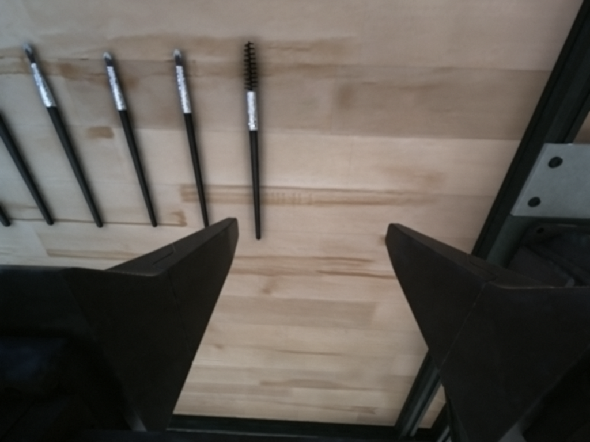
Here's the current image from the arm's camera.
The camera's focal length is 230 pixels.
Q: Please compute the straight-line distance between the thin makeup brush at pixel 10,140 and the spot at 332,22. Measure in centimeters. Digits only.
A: 26.6
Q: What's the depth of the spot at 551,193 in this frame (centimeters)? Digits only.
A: 17.3
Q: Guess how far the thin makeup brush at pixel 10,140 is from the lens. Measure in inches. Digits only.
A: 7.4
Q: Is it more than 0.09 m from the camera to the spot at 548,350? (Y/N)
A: N
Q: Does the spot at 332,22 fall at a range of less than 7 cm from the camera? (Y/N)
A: N
